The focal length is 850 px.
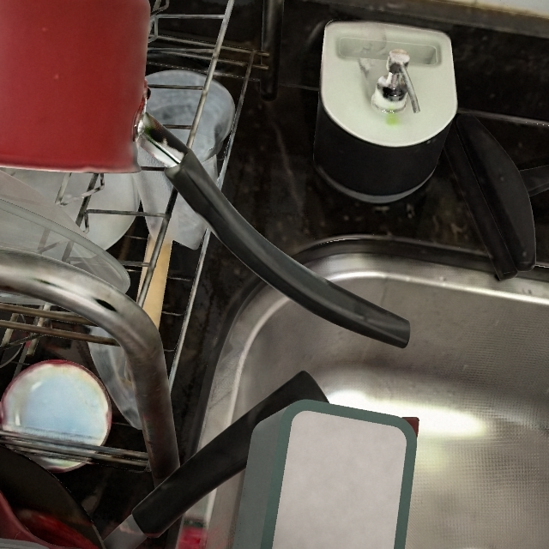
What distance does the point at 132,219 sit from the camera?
628 mm

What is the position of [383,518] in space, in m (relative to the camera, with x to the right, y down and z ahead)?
(0.035, 0.078, 0.271)

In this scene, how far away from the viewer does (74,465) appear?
0.537m

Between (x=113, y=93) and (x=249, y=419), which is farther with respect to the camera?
(x=249, y=419)

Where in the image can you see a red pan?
(89, 106)

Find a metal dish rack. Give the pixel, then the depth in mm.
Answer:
(152, 401), 392 mm

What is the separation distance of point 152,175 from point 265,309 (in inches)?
5.12

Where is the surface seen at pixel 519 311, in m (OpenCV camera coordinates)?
(0.194, 0.029, 0.674)

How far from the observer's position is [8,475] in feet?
1.689

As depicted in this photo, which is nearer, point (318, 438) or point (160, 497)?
point (318, 438)

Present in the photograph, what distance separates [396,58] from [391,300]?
198 mm

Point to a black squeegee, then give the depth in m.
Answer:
(508, 258), 0.645 m

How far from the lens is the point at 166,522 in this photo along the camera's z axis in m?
0.461

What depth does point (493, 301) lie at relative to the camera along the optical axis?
66.9cm

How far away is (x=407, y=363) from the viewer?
0.759m

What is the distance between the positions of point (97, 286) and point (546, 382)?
0.524 meters

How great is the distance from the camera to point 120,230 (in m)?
0.617

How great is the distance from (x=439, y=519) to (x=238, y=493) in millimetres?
180

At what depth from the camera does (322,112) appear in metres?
0.637

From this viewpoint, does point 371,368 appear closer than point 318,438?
No
